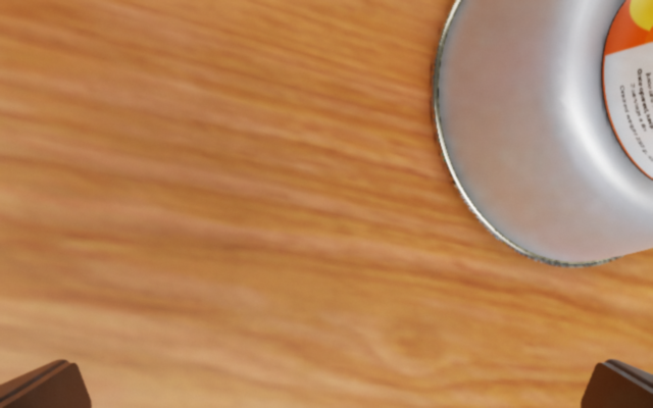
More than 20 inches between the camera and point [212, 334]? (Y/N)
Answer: N
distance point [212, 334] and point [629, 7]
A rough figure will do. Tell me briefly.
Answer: The real-world distance between point [212, 334] and point [629, 7] is approximately 6 inches.
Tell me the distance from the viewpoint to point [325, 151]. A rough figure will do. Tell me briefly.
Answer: The camera is separated from point [325, 151] by 9 inches.
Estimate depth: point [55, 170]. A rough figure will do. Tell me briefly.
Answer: The camera sees point [55, 170] at a depth of 8 inches.
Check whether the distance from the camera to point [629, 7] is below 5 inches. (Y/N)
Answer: N
